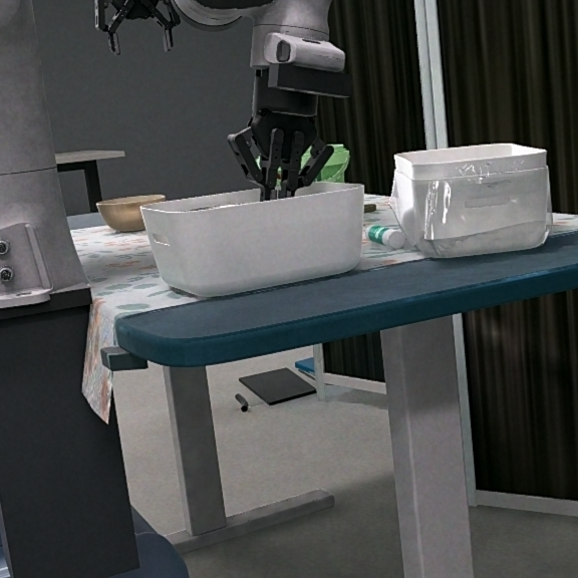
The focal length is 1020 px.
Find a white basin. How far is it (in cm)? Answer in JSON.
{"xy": [252, 243], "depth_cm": 110.1}
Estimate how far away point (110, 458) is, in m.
1.197
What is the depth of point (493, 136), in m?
2.071
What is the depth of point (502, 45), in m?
2.016
